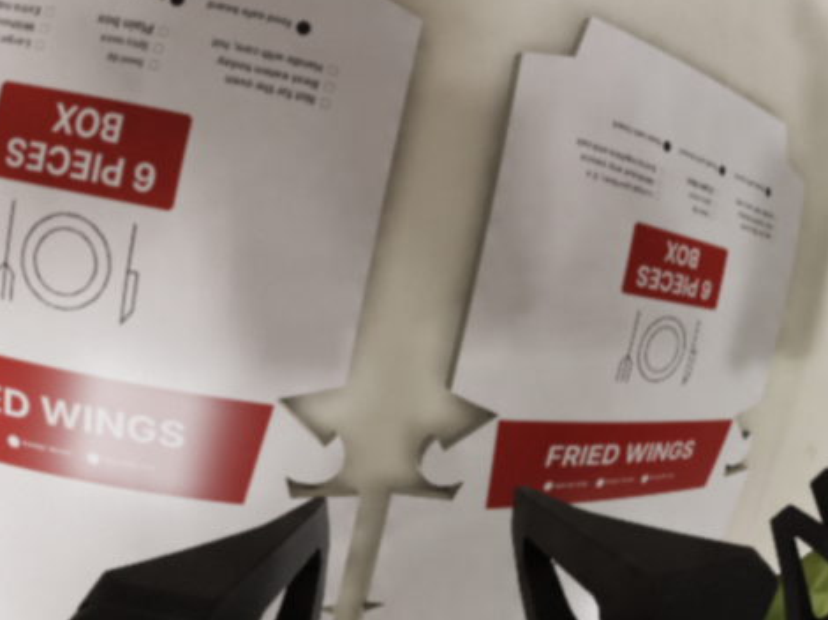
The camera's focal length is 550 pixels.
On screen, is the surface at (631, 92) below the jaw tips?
No.

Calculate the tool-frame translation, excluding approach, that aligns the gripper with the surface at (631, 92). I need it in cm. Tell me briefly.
It's 9.0 centimeters right and 12.2 centimeters up.

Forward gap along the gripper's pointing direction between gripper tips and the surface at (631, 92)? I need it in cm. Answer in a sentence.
Moving straight along its axis, the tool tip reaches the level of the surface at (631, 92) after 9.9 centimeters.

